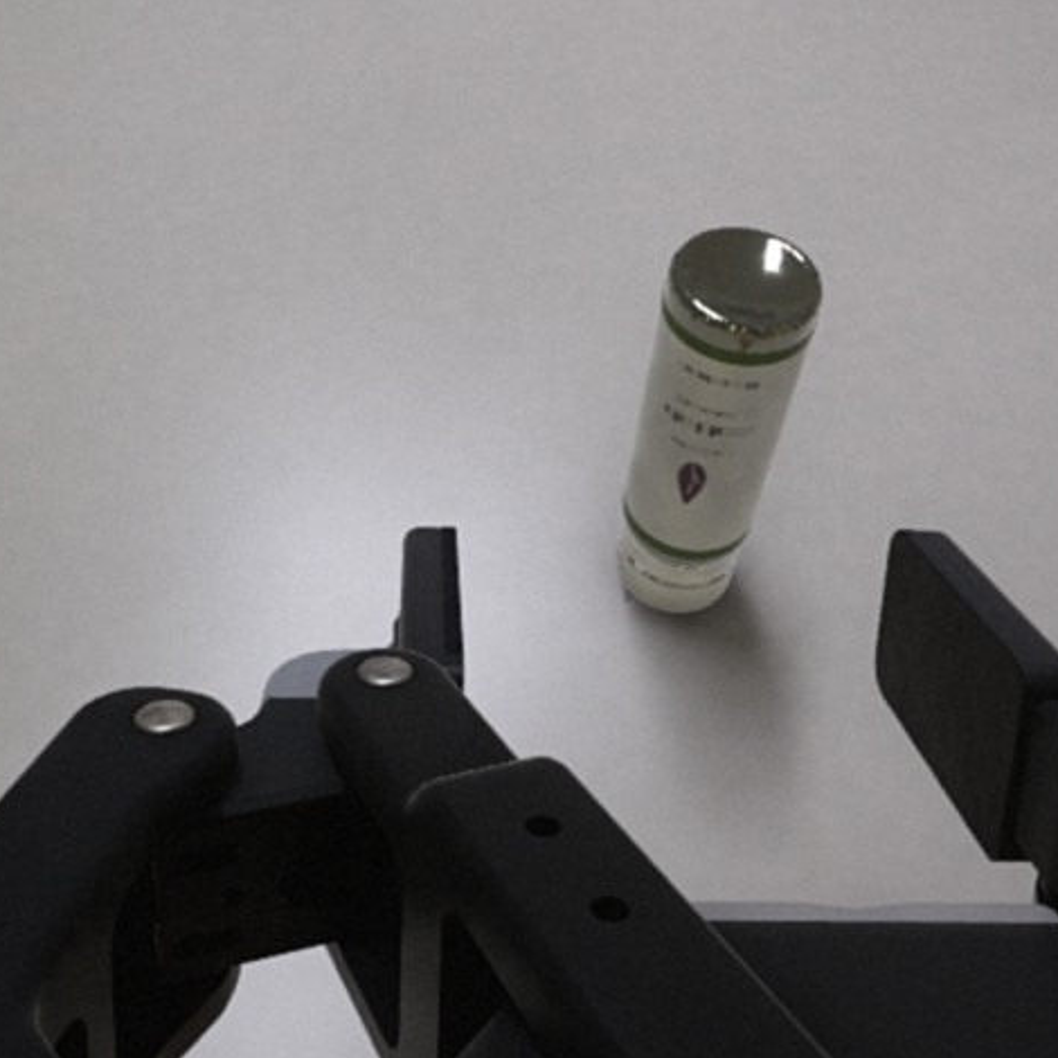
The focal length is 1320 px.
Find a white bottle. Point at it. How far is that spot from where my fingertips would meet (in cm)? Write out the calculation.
Where the fingertips would meet: pixel (664, 585), depth ≈ 16.8 cm
White bottle: pixel (730, 323), depth ≈ 19.4 cm
Forward = object depth - fingertip depth = 19.4 - 16.8 = 2.6 cm
Right of the fingertips ≈ 1.3 cm
Down from the fingertips ≈ -3.4 cm
Total distance = sqrt(forward^2 + right^2 + down^2) = sqrt(2.6^2 + 1.3^2 + (-3.4)^2) = 4.5 cm
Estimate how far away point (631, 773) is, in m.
0.229
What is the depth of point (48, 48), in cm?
36.9
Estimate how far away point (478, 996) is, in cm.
9.4
